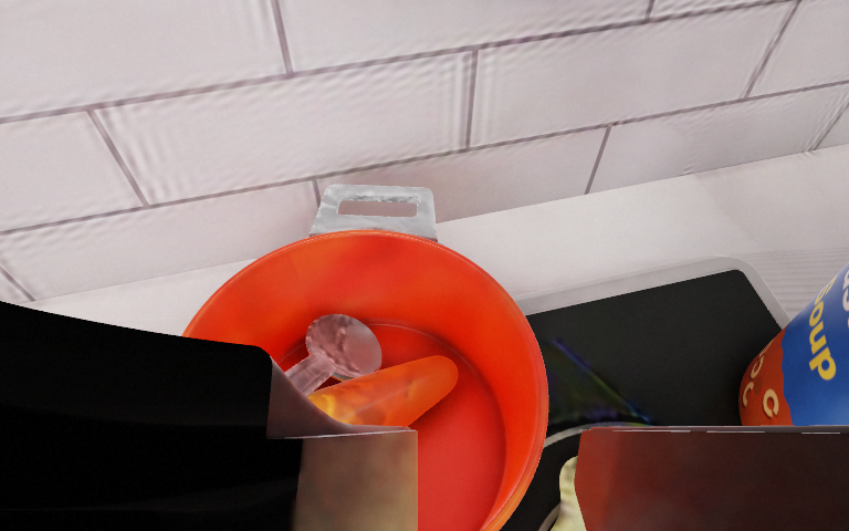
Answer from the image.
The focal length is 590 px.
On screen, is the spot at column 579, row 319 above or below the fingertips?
above
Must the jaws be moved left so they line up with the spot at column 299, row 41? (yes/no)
yes
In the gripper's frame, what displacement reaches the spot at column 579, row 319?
4 centimetres right, 3 centimetres down, 9 centimetres forward
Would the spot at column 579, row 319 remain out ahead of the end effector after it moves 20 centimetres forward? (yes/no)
no
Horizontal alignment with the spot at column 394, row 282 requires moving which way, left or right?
left
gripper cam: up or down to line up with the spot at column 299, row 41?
up
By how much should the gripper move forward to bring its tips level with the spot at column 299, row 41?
about 9 centimetres
